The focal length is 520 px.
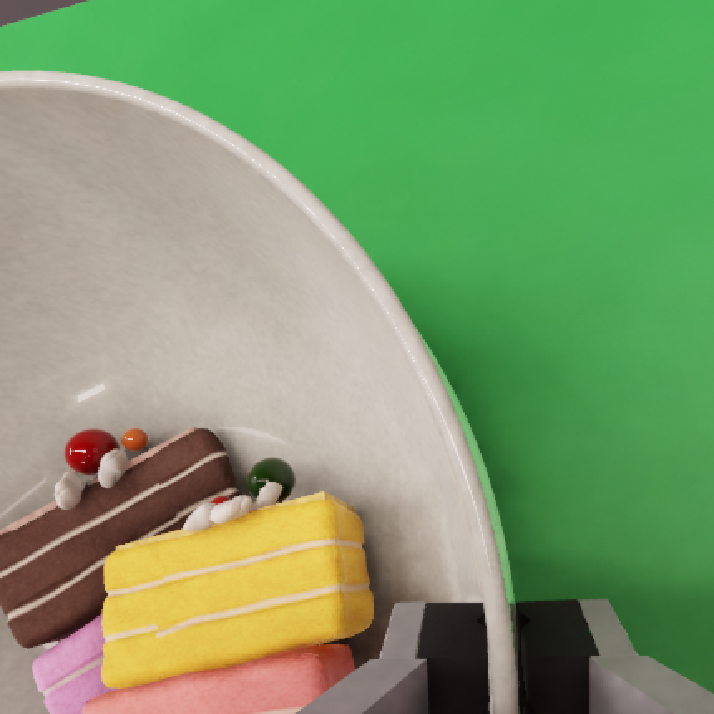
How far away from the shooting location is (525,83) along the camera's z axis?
173 millimetres

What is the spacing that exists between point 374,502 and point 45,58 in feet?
0.79

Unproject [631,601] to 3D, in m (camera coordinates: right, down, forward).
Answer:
(0.077, 0.068, 0.128)

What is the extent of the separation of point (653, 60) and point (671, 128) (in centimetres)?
2.4

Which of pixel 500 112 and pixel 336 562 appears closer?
pixel 336 562

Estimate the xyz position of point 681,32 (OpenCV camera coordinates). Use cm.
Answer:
(10.3, -10.1, 15.6)

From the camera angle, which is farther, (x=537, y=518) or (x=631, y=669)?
(x=537, y=518)

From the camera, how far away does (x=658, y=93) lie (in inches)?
6.09

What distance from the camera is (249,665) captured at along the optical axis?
0.394 ft

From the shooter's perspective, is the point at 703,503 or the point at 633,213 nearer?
the point at 703,503

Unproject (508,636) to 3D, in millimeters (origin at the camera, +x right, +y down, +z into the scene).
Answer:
(18, 33, 56)

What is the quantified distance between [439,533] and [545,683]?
0.07 meters

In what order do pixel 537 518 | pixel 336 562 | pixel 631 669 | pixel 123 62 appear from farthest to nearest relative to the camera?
pixel 123 62 → pixel 537 518 → pixel 336 562 → pixel 631 669

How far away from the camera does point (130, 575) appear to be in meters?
0.14

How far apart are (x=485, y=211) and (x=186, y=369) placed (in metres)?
0.11

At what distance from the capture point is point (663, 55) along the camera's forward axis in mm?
157

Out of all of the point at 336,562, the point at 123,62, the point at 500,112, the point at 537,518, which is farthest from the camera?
the point at 123,62

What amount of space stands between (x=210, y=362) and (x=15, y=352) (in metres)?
0.05

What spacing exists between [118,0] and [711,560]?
30.8 cm

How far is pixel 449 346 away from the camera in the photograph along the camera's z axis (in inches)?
6.50

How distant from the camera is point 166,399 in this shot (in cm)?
18.5

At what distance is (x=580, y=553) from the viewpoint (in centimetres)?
13.6

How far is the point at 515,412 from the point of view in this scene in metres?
0.15
